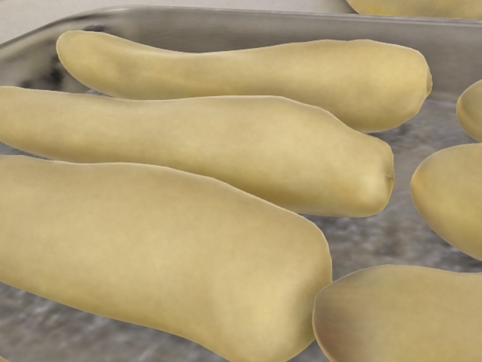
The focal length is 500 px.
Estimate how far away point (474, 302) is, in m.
0.060
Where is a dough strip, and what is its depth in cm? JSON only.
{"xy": [146, 232], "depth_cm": 8.8}
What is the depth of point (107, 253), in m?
0.086
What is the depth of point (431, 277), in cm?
6.6
